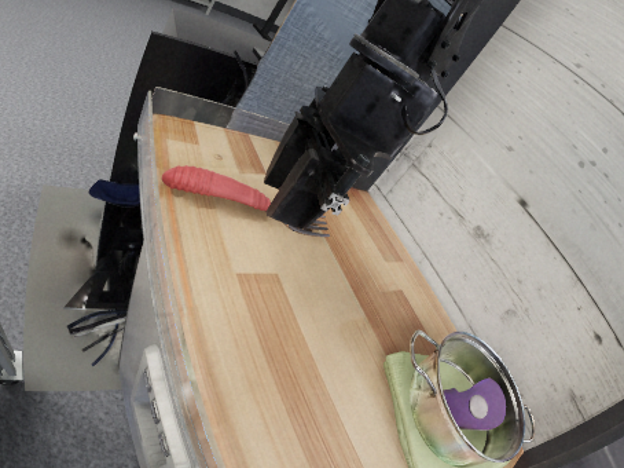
Is the silver metal container at pixel (476, 361) more than 100 millimetres from where the picture was taken?
Yes

How far are the fork at pixel (194, 183) and the silver metal container at pixel (476, 361) from each other?
236 millimetres

How far away from the viewer does the fork at pixel (194, 183) sit?
210 millimetres

How much extra depth does point (125, 438) have over point (446, 54)?
309 millimetres

Say the depth of point (413, 59).
144 millimetres

Which one is more distant from the lens: point (21, 236) or point (500, 417)?
Point (21, 236)

How far from the camera would you say point (298, 214) is?
191 millimetres

